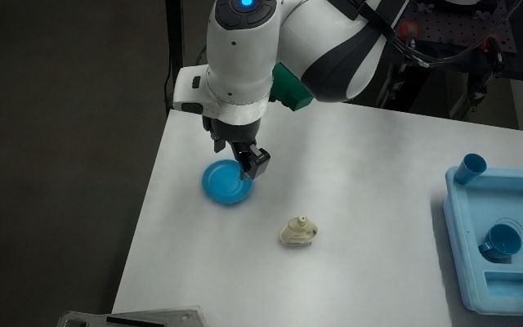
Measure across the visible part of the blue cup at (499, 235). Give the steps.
True size ≈ 6.1 cm
Edge pixels: (499, 223), (499, 258)
Apparent size = 258 - 223 = 35 px
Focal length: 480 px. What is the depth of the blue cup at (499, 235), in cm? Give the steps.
Distance from the camera = focal length · true size / apparent size = 480 · 6.1 / 35 = 83.7 cm
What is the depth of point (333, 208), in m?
0.937
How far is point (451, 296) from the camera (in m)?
0.864
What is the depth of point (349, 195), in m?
0.954
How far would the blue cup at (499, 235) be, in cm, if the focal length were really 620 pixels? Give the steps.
Distance from the camera = focal length · true size / apparent size = 620 · 6.1 / 35 = 108.1 cm
